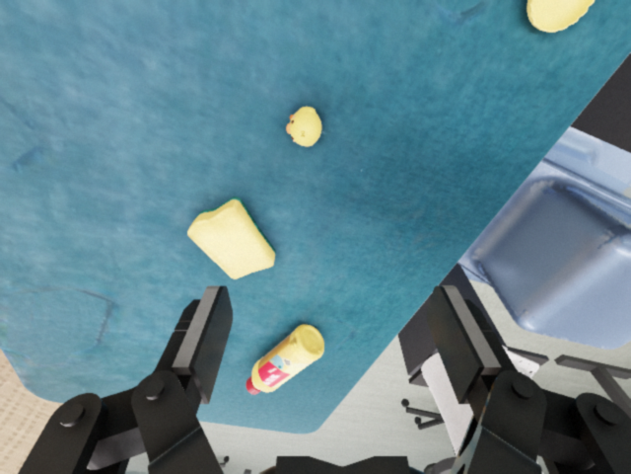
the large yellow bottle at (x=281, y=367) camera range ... 48.2 centimeters
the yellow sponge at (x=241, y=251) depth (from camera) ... 36.9 centimeters
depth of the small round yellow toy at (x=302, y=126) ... 27.3 centimeters
